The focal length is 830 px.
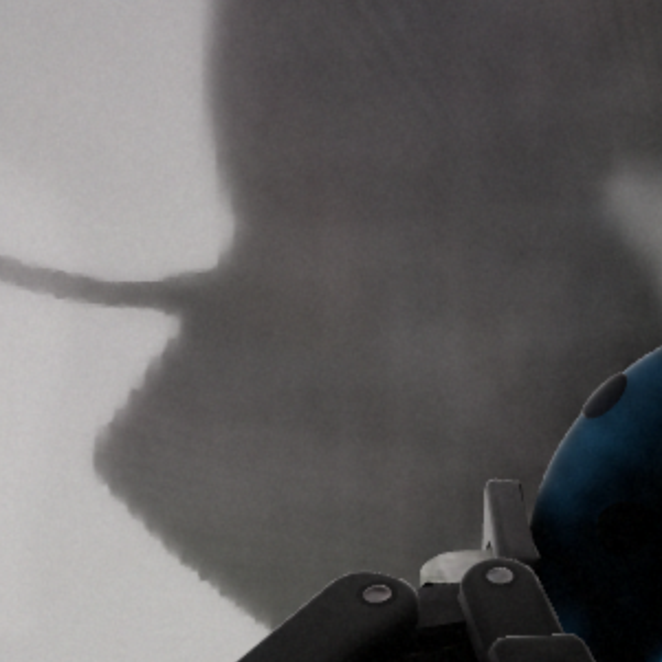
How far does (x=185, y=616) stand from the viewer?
0.671ft

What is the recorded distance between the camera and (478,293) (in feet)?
0.590

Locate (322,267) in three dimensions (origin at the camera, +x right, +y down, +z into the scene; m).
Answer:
(-0.001, -0.013, 0.183)

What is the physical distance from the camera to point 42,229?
18.8 cm

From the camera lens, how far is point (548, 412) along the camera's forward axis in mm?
183

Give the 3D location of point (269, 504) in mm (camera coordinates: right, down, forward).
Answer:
(-14, 41, 196)

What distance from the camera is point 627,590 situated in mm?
138

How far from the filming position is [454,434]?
187 mm

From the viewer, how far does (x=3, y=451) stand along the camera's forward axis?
0.200 m

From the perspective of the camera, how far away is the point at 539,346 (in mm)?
181

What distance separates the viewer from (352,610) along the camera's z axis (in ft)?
0.372

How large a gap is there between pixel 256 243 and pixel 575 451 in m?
0.082

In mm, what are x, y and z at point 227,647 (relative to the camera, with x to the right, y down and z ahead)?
(-25, 78, 205)

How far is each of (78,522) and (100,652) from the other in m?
0.035
